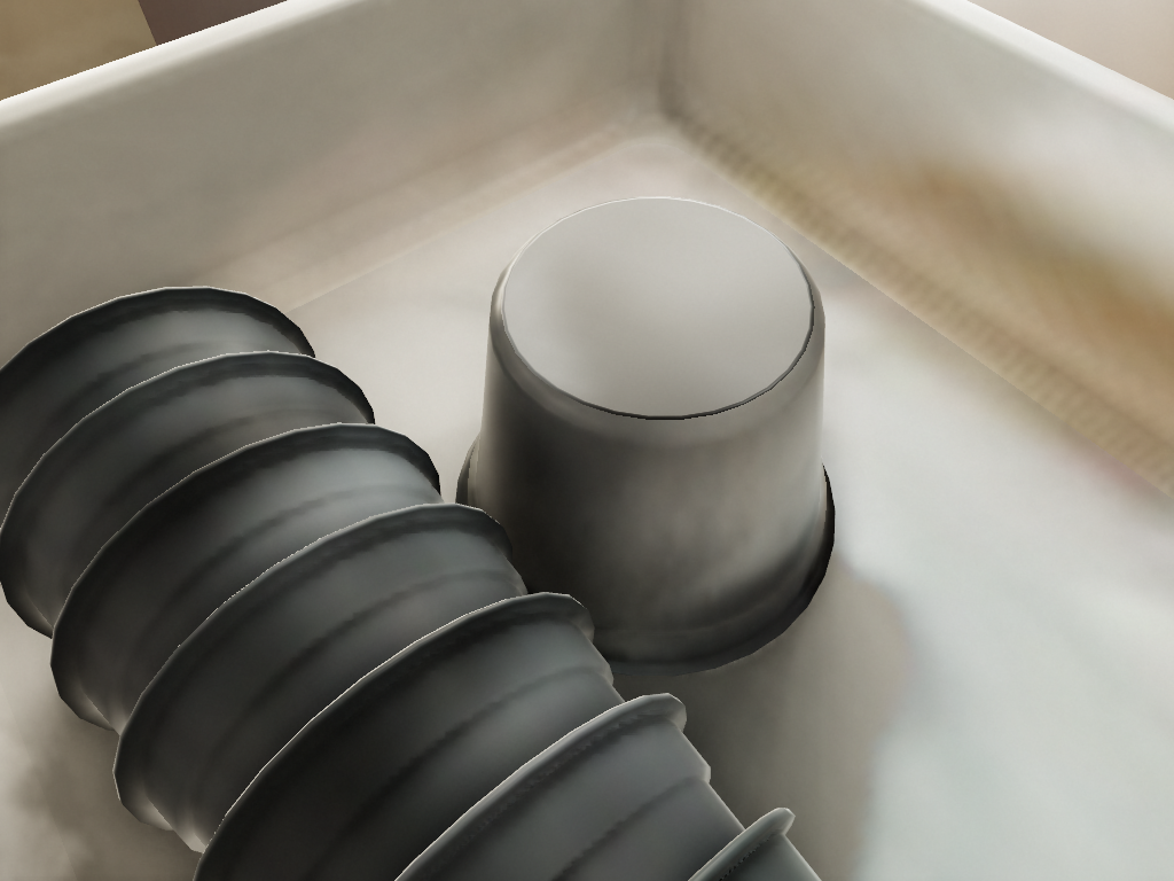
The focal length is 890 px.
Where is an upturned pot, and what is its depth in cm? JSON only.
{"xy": [609, 462], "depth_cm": 10.2}
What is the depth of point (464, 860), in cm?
7.1
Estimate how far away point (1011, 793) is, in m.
0.117
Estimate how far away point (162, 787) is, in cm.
8.6
